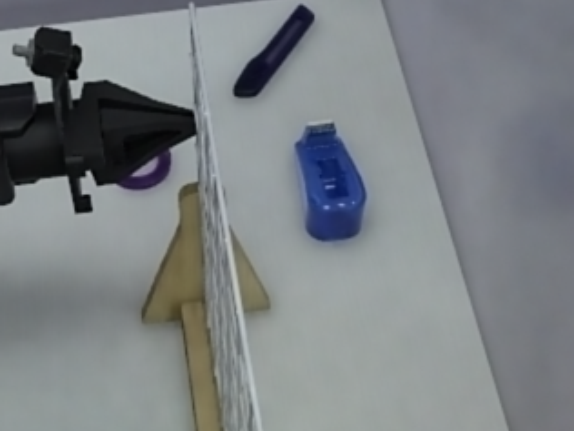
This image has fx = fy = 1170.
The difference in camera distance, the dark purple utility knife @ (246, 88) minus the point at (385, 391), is 8.1 inches.
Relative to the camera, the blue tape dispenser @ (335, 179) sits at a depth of 47.8 inches.
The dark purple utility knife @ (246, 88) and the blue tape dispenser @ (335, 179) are 6.1 inches apart.
